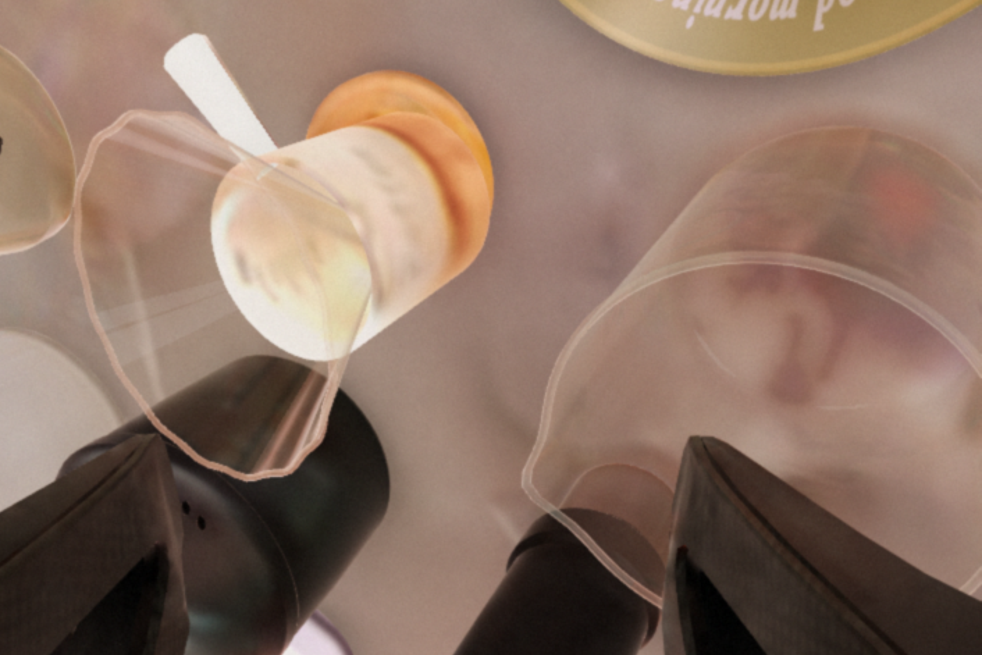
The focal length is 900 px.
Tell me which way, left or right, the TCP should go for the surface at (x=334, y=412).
left

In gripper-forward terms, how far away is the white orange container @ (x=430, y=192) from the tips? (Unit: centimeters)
18.2

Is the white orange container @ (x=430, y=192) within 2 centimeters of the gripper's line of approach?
nope

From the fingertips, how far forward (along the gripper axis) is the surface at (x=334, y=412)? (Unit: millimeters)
231

